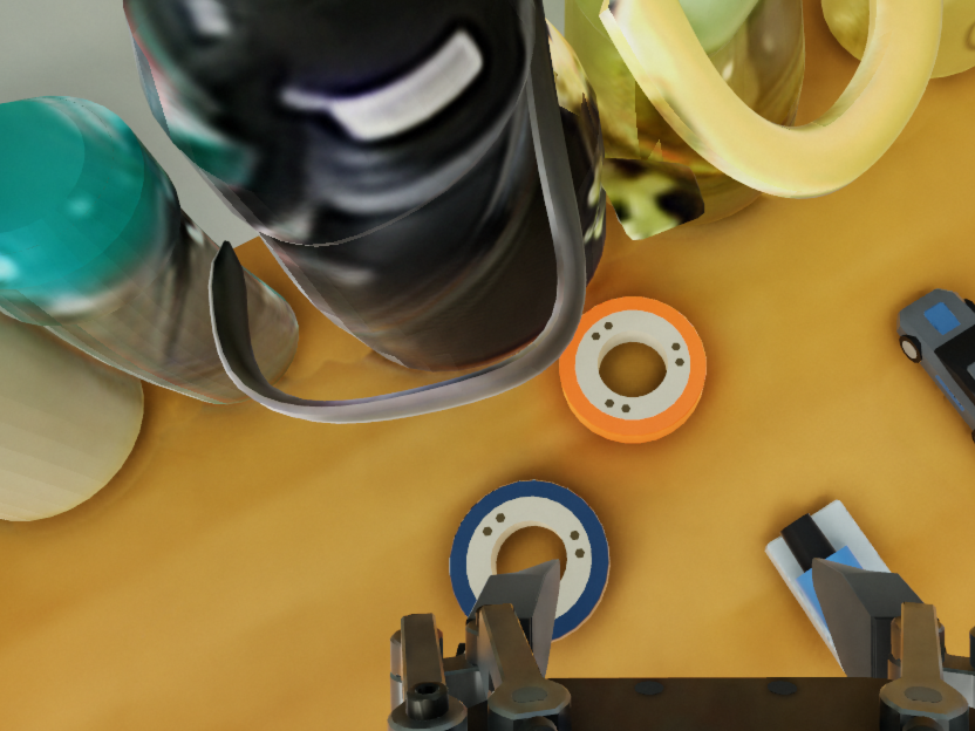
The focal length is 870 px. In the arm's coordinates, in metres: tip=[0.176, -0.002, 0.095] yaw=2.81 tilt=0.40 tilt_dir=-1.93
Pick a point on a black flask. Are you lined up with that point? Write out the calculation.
Black flask: pixel (476, 217)
Going straight down, the gripper lands at: (674, 588)
Gap right in the image ≈ -0.055 m
Gap up in the image ≈ 0.089 m
Image right, in the arm's axes = (cos(yaw), sin(yaw)) = (cos(2.81), sin(2.81)) = (-0.946, 0.326)
Image up, in the arm's axes = (-sin(yaw), cos(yaw)) = (-0.326, -0.946)
Move = gap right × image right + gap up × image up = -0.055 × (-0.946, 0.326) + 0.089 × (-0.326, -0.946) = (0.023, -0.102) m
Target = tip + move = (0.176, -0.002) + (0.023, -0.102) = (0.199, -0.104) m
Length of the move = √(0.023² + (-0.102)²) = 0.105 m
Lined up (within 0.02 m)? 0.105 ≥ 0.02, so no
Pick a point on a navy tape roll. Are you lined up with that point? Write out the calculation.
Navy tape roll: pixel (586, 587)
Going straight down, the gripper lands at: (674, 588)
Gap right in the image ≈ -0.028 m
Gap up in the image ≈ 0.000 m
Image right, in the arm's axes = (cos(yaw), sin(yaw)) = (cos(2.81), sin(2.81)) = (-0.946, 0.326)
Image up, in the arm's axes = (-sin(yaw), cos(yaw)) = (-0.326, -0.946)
Move = gap right × image right + gap up × image up = -0.028 × (-0.946, 0.326) + 0.000 × (-0.326, -0.946) = (0.026, -0.009) m
Target = tip + move = (0.176, -0.002) + (0.026, -0.009) = (0.202, -0.011) m
Length of the move = √(0.026² + (-0.009)²) = 0.028 m
Lined up (within 0.02 m)? 0.028 ≥ 0.02, so no
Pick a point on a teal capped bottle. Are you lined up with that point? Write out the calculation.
Teal capped bottle: pixel (154, 280)
Going straight down, the gripper lands at: (674, 588)
Gap right in the image ≈ -0.147 m
Gap up in the image ≈ 0.076 m
Image right, in the arm's axes = (cos(yaw), sin(yaw)) = (cos(2.81), sin(2.81)) = (-0.946, 0.326)
Image up, in the arm's axes = (-sin(yaw), cos(yaw)) = (-0.326, -0.946)
Move = gap right × image right + gap up × image up = -0.147 × (-0.946, 0.326) + 0.076 × (-0.326, -0.946) = (0.114, -0.120) m
Target = tip + move = (0.176, -0.002) + (0.114, -0.120) = (0.290, -0.122) m
Length of the move = √(0.114² + (-0.120)²) = 0.166 m
Lined up (within 0.02 m)? 0.166 ≥ 0.02, so no
